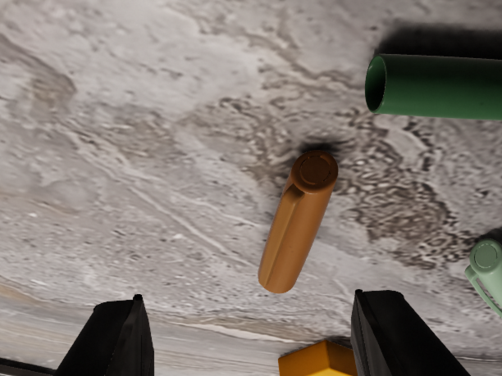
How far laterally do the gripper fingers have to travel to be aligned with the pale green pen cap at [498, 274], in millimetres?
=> 84 mm right
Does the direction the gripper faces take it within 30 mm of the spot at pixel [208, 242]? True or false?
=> False
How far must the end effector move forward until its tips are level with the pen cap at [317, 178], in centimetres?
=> 5.4 cm
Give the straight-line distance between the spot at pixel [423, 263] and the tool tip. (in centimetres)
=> 12.6 cm
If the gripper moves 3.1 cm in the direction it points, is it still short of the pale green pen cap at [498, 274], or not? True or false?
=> True
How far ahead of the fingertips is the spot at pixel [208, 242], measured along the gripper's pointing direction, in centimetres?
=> 7.4 cm
